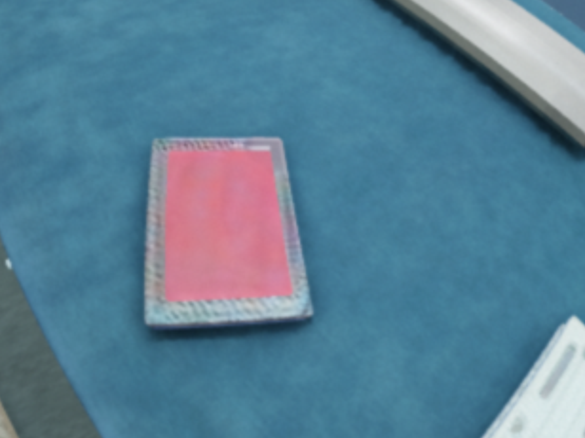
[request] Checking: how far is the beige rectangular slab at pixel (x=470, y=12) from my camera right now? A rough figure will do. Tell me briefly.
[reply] Around 16 inches.
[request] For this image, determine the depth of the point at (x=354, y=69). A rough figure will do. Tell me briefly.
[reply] Roughly 15 inches.
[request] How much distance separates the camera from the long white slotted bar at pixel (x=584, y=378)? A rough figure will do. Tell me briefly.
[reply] Roughly 9 inches from the viewpoint.
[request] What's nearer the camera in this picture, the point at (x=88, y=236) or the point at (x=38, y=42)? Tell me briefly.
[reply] The point at (x=88, y=236) is nearer the lens.
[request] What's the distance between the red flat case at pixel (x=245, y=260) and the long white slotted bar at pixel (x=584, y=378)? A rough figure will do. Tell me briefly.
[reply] The distance is about 8 inches.
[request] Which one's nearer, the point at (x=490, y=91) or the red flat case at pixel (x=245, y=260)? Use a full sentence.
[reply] The closer one is the red flat case at pixel (x=245, y=260).
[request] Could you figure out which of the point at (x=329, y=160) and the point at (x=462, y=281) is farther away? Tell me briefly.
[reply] It's the point at (x=329, y=160).
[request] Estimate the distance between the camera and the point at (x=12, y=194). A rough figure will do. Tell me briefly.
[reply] Somewhere near 11 inches.
